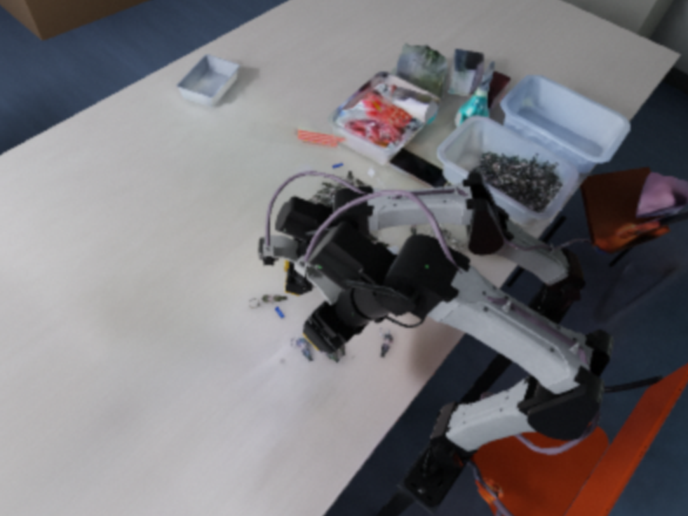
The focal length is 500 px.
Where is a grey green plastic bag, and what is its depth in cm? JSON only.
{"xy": [432, 72], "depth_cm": 145.3}
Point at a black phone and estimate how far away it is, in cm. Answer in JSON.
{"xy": [420, 173], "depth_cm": 135.0}
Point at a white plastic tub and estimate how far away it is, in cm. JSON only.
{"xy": [467, 135], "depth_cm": 137.1}
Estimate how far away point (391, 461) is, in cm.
169.1
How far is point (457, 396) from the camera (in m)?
1.834
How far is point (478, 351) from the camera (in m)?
1.940
